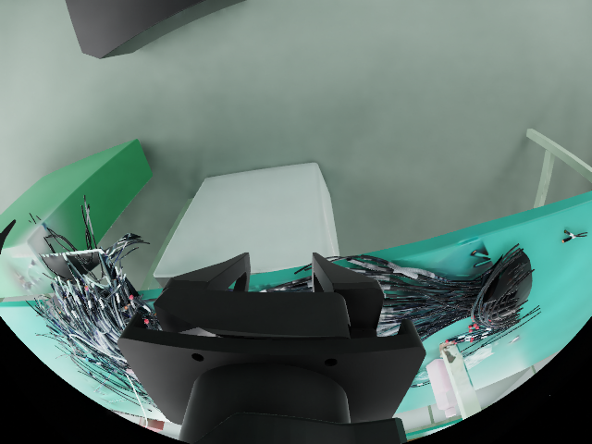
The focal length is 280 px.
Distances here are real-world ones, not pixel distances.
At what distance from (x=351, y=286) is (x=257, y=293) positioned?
34mm

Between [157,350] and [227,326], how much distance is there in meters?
0.024

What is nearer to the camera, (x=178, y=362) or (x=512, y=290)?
(x=178, y=362)

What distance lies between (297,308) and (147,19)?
87.7cm

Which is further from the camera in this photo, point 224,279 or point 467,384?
point 467,384

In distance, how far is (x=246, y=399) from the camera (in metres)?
0.061

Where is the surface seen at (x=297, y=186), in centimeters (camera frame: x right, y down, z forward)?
(0.5, -12.6, 96.7)

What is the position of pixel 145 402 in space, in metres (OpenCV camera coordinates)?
(-0.760, 0.914, 1.034)

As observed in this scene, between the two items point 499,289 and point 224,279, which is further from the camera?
point 499,289

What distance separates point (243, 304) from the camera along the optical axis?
0.300 ft

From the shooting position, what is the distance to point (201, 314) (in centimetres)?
8.8

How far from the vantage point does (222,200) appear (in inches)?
38.08

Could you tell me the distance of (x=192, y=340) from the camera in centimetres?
7.4

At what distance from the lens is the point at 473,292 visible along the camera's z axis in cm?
45.3

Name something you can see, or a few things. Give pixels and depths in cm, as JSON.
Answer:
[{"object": "pale rectangular post", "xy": [451, 350], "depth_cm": 59.0}]

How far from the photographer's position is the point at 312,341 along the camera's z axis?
0.076m

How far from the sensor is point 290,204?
2.877 feet

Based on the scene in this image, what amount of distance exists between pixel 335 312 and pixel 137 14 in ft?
2.981
